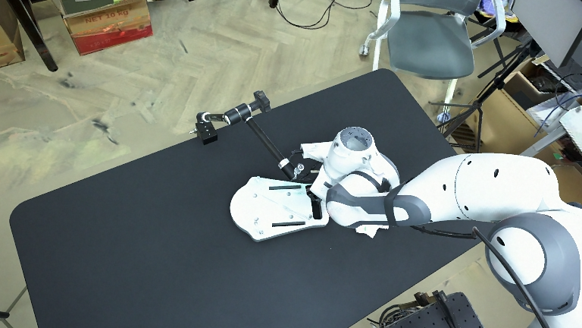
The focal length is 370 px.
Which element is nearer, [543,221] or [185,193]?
[543,221]

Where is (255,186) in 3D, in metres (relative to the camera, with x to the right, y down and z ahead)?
(-0.103, 0.065, 1.097)

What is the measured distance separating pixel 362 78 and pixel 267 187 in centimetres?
57.7

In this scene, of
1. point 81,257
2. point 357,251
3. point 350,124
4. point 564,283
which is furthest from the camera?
point 350,124

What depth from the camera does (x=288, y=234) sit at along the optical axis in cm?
107.3

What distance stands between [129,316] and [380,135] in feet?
3.012

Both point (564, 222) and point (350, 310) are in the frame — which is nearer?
point (564, 222)

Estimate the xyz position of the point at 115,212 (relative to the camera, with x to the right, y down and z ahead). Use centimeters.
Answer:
(-48.0, 13.2, 102.5)

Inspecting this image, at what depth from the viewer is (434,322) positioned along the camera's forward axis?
1.021m

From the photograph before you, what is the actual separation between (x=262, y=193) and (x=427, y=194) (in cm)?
55.9

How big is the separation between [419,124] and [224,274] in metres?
0.829

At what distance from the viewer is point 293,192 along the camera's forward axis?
110.3 centimetres

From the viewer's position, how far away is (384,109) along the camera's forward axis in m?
1.329

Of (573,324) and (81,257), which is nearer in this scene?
(573,324)

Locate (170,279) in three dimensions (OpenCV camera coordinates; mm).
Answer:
(-311, 298, 972)

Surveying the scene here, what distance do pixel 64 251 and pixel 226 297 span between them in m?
0.431

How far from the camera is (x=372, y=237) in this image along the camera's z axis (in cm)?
110.8

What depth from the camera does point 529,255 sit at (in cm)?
43.3

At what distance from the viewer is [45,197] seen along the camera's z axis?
1015 mm

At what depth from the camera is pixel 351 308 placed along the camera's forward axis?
100.9cm

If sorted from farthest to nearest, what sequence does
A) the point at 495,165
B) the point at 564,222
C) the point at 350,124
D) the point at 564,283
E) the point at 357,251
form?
the point at 350,124 → the point at 357,251 → the point at 495,165 → the point at 564,222 → the point at 564,283

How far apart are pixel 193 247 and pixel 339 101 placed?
691 mm

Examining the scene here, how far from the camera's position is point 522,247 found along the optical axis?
1.443ft
